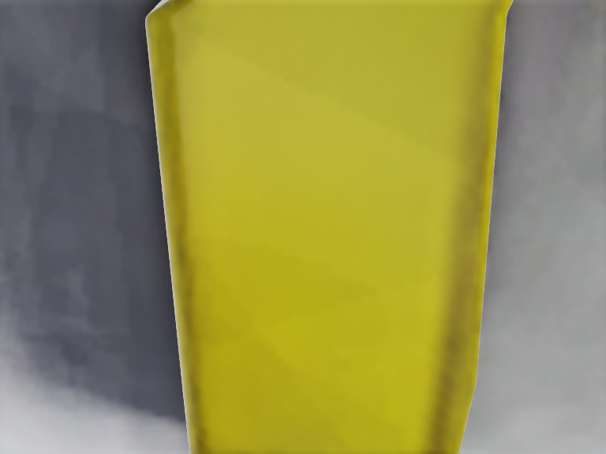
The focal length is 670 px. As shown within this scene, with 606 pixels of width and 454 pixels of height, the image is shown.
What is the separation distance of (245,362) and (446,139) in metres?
0.031

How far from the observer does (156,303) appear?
92mm

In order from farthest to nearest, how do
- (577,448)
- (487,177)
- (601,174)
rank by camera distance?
(577,448) > (601,174) > (487,177)

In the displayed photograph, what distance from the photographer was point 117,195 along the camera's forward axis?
81mm

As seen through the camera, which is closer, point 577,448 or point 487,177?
point 487,177

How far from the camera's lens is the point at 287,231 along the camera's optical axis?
59 mm

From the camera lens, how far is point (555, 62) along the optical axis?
0.069 m

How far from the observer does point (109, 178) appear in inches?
3.15

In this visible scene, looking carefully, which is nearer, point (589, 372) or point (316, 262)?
point (316, 262)

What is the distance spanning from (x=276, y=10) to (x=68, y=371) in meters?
0.073

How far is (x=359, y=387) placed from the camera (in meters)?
0.069

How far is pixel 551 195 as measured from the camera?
7.9cm

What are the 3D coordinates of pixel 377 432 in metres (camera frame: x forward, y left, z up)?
(0.072, -0.008, -0.022)

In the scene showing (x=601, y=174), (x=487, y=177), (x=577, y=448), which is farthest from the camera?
(x=577, y=448)

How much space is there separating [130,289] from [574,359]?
0.063 m

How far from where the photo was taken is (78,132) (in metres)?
0.077

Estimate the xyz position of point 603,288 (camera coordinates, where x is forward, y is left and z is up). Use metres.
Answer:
(0.087, -0.039, -0.008)

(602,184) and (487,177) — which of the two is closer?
(487,177)

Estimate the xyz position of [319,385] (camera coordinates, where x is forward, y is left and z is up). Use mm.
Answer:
(69, -2, -16)

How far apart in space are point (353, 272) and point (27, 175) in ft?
0.144

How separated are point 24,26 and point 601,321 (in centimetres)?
8.0

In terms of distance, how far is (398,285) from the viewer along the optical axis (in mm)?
61

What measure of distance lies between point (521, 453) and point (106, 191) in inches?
3.04
